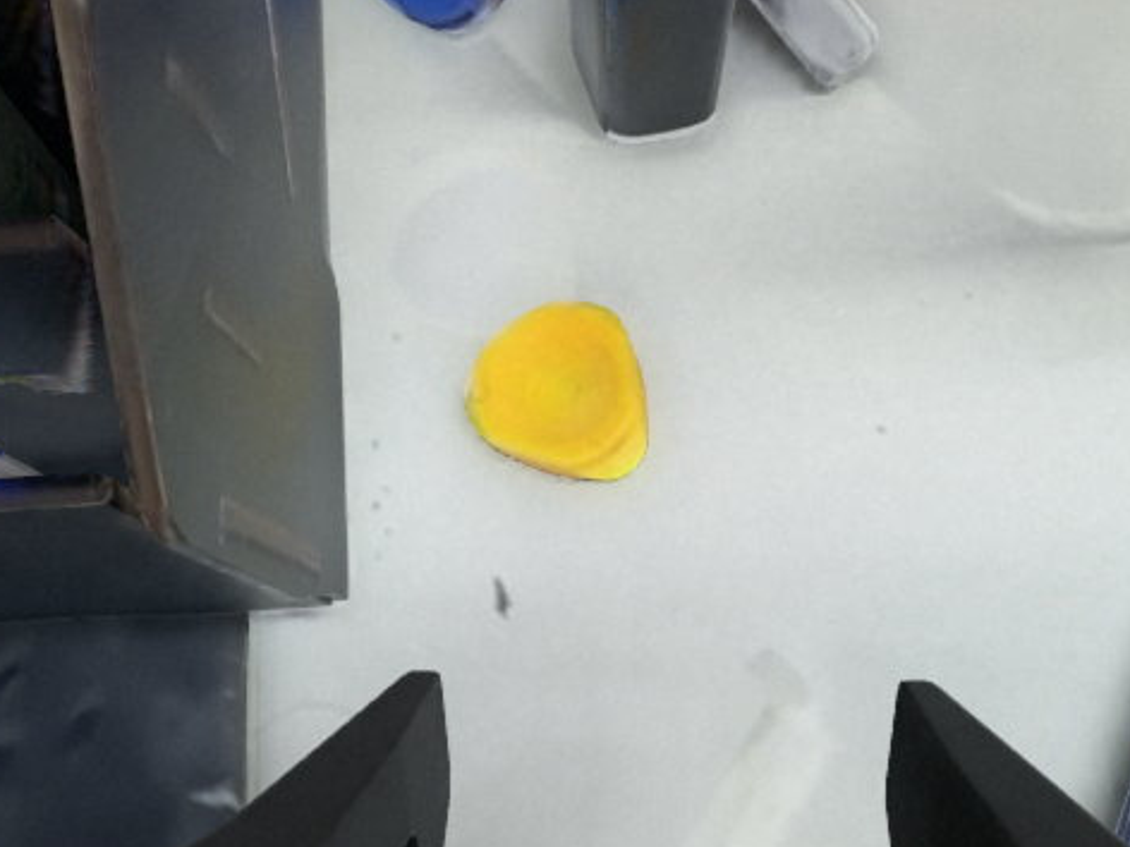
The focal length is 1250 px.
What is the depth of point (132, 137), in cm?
12.4
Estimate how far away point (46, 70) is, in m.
0.129
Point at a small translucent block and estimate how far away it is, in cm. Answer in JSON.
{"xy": [829, 15], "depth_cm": 20.2}
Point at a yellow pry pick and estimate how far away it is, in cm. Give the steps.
Pixel: (587, 400)
Opposite edges: (464, 390), (645, 390)
Apparent size = 645 − 464 = 181 px
Actual size ≈ 3.0 cm
Depth = focal length × actual size / apparent size = 1250 × 3.0 / 181 = 20.7 cm
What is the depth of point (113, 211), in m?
0.118
